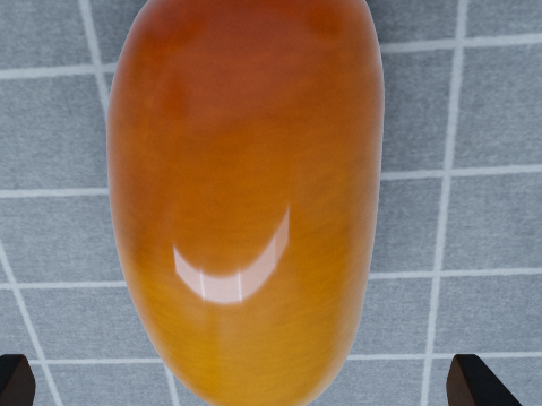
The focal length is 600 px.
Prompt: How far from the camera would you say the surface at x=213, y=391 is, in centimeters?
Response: Around 14.0 centimeters

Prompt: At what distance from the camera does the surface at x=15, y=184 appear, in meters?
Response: Around 0.184 meters

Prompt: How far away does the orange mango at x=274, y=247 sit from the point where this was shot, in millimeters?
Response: Around 114 millimeters

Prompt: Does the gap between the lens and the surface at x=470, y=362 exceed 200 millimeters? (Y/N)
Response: N

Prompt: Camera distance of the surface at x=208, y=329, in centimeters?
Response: Around 12.4 centimeters

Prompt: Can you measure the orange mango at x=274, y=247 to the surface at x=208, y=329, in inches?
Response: Around 0.9 inches

